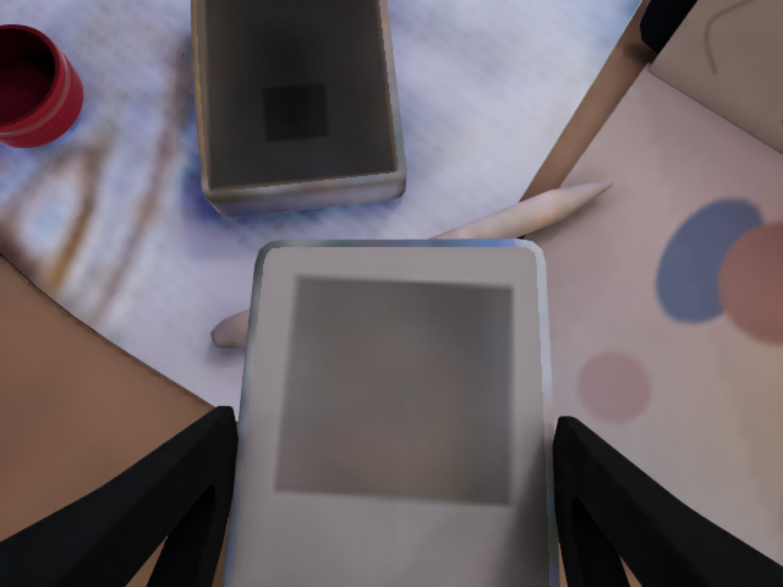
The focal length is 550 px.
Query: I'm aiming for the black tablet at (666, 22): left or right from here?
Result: right
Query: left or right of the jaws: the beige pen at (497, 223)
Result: right
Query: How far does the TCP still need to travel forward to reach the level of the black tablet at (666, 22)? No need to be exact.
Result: 14 cm
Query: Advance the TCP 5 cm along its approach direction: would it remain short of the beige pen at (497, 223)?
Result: yes
